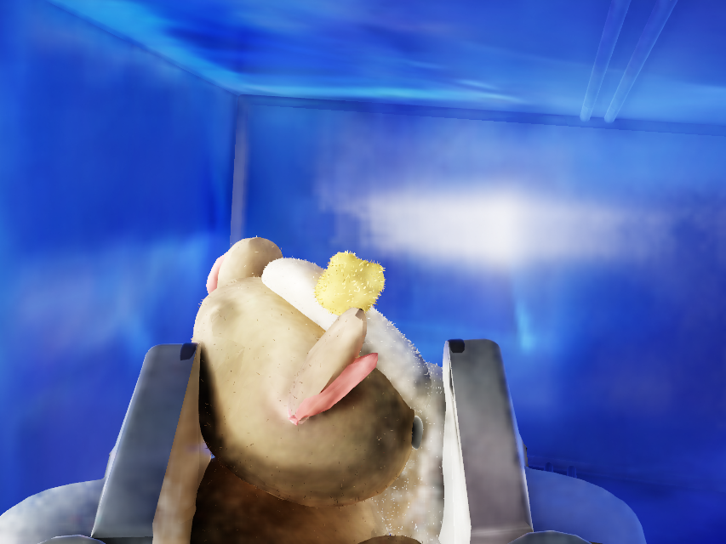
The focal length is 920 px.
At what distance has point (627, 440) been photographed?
24.4 cm

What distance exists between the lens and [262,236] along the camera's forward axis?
0.26 meters

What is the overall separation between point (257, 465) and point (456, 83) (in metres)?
0.12

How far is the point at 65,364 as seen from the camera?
0.18m

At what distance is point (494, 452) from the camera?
4.21 inches

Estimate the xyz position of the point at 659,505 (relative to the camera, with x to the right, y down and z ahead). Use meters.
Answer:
(0.074, 0.058, 0.230)

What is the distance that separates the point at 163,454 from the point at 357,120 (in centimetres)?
15.6

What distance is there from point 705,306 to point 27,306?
0.539ft

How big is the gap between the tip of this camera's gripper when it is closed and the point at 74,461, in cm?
7.6

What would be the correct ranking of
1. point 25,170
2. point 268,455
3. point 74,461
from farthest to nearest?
point 74,461 → point 25,170 → point 268,455

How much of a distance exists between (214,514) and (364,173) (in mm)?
143

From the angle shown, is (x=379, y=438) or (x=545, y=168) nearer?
(x=379, y=438)

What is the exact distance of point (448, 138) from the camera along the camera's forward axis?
0.802 feet

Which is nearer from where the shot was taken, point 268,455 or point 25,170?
point 268,455

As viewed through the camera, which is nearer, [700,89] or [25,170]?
[25,170]

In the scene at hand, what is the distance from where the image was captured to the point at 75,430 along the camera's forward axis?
185mm

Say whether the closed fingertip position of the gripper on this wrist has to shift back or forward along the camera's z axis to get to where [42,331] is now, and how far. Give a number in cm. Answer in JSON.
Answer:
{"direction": "forward", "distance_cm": 3.5}

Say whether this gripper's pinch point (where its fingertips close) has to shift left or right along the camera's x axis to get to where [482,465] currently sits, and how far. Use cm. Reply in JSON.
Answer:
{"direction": "right", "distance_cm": 1.9}

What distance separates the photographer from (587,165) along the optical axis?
0.24 meters

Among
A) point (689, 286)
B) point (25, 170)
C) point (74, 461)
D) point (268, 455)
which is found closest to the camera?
point (268, 455)

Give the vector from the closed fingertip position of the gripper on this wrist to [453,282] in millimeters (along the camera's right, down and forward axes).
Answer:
(30, -15, 114)

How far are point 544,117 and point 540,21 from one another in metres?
0.10

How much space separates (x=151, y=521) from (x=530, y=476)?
0.04 m

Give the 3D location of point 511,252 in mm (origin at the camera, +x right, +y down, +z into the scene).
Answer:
(39, -5, 245)

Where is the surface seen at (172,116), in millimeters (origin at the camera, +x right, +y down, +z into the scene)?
(-44, -36, 214)

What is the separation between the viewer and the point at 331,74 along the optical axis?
20.9cm

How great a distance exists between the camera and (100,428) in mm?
195
